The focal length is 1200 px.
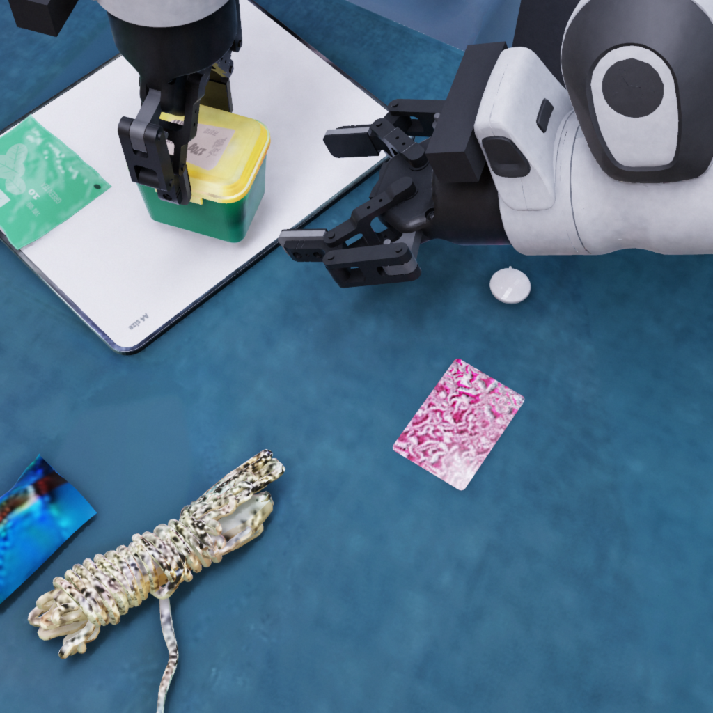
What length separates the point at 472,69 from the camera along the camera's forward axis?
0.718 m

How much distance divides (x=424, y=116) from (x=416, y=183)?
6.7 cm

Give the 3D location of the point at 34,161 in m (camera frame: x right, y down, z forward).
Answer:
(-0.242, -0.147, 0.903)

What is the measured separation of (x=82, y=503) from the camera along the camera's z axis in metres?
0.772

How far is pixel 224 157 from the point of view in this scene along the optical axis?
80.8 centimetres

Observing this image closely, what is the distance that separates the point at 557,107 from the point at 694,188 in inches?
3.93

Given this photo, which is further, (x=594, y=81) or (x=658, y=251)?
(x=658, y=251)

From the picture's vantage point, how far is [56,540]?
75.7 cm

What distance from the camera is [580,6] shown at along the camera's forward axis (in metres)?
0.631

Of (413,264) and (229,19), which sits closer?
(229,19)

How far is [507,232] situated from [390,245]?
0.075 meters

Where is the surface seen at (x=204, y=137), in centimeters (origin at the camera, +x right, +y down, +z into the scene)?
(-10.3, -14.8, 81.5)

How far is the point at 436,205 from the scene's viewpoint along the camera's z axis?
74.9 centimetres

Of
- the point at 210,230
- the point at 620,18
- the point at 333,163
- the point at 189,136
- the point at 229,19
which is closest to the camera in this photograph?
the point at 620,18

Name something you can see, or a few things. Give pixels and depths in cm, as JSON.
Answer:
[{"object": "green packet", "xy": [49, 166], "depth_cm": 90.2}, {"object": "white disc", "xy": [500, 282], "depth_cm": 86.3}, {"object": "playing card", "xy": [452, 423], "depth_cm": 81.6}, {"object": "blue packet", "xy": [42, 496], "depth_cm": 76.2}]

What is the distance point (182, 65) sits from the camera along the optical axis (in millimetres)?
698

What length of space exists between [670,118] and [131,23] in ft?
0.982

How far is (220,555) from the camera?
29.30 inches
